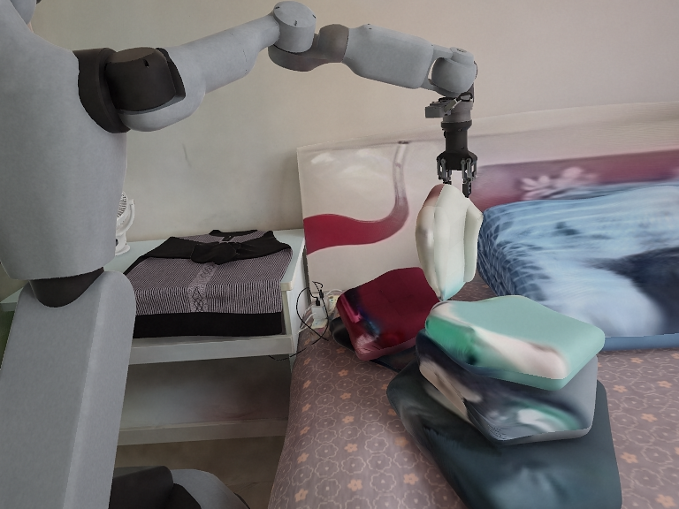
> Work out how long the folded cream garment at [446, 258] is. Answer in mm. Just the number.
273
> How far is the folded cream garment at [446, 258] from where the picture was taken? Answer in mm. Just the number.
1139
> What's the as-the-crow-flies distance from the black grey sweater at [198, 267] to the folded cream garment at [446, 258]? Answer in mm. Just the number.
736
